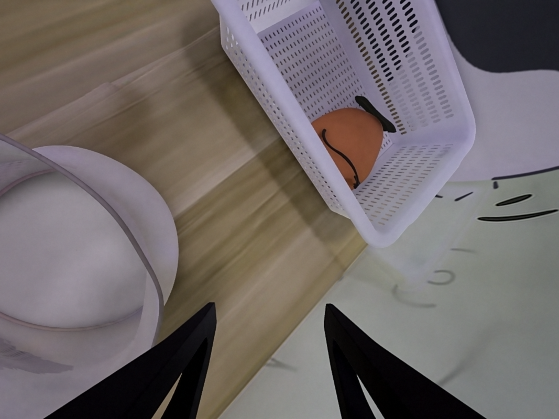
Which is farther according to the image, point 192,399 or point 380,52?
point 380,52

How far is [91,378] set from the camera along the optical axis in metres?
0.16

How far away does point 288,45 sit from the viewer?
0.30m

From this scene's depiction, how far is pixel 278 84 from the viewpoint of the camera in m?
0.19

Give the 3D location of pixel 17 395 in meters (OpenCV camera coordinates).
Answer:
(-0.191, 0.136, 0.148)

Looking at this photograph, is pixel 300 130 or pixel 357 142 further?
pixel 357 142

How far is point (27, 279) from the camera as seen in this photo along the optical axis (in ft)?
0.64

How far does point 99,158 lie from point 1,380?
17.7cm

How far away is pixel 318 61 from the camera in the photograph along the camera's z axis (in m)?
0.33

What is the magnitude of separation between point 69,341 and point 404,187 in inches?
16.90

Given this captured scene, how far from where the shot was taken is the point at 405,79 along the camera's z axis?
0.33m

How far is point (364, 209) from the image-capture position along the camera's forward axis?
0.31m

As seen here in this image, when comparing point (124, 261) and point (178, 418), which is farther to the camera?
point (124, 261)

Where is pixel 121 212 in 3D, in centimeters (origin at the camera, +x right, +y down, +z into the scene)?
(-10.0, 0.2, 13.1)

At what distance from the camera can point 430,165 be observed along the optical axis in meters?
0.31

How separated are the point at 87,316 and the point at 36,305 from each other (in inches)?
1.71

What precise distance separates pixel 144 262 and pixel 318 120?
0.29 metres
